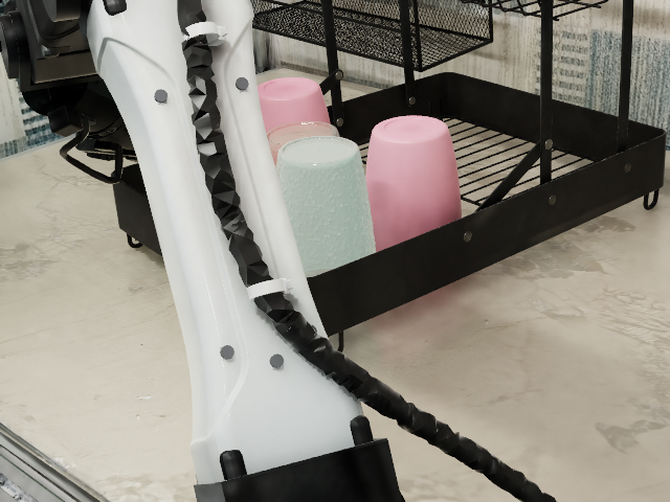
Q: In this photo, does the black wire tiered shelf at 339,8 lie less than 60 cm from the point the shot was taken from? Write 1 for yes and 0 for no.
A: 0
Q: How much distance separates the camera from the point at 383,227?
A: Roughly 85.7 cm.
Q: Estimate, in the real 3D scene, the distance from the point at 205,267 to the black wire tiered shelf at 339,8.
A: Roughly 102.1 cm.
